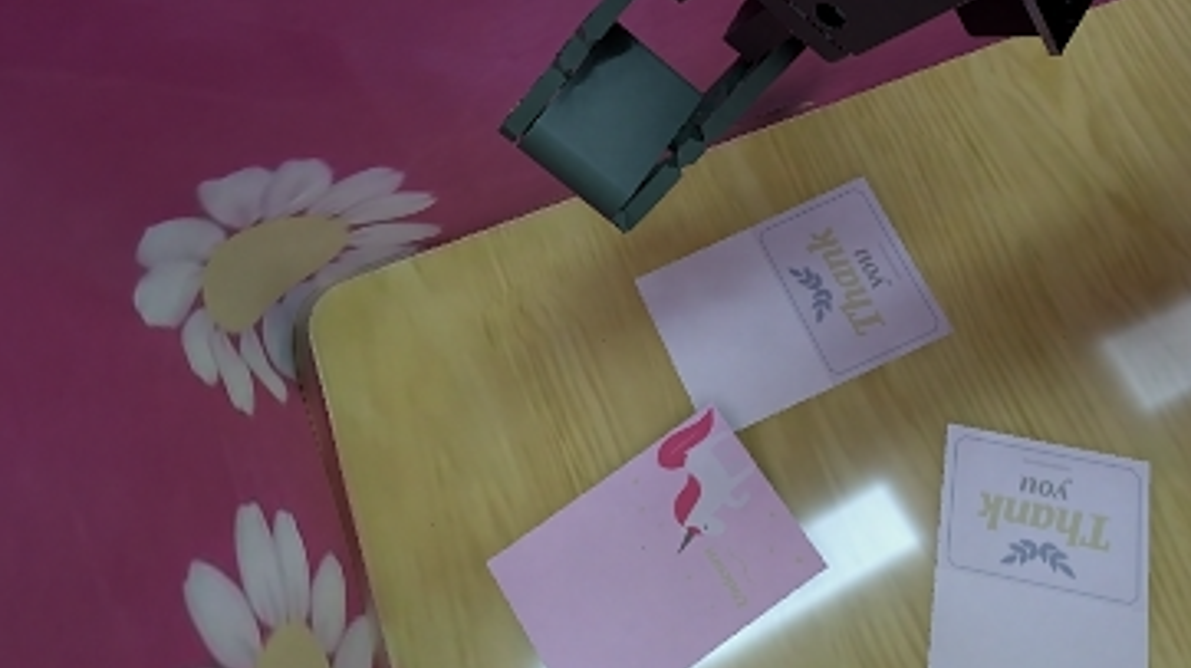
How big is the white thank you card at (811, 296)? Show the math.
Real size ≈ 14.0 cm
Opposite edges: (671, 361), (907, 253)
Size in pixels = √((907 - 671)² + (361 - 253)²) = 260 px
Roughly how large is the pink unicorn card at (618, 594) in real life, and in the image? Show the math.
Real size ≈ 14.0 cm
Opposite edges: (536, 653), (771, 487)
Size in pixels = √((771 - 536)² + (653 - 487)²) = 288 px
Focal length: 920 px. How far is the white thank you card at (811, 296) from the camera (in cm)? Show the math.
Depth = focal length · real size / size in pixels = 920 · 14.0 / 260 = 49.5 cm
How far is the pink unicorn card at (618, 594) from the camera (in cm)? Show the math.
Depth = focal length · real size / size in pixels = 920 · 14.0 / 288 = 44.7 cm
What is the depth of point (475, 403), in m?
0.496
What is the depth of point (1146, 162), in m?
0.505
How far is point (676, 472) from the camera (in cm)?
46.9
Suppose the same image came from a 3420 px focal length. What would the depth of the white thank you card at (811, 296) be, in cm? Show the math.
Depth = focal length · real size / size in pixels = 3420 · 14.0 / 260 = 184.2 cm
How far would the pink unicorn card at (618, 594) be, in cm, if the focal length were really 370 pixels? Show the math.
Depth = focal length · real size / size in pixels = 370 · 14.0 / 288 = 18.0 cm
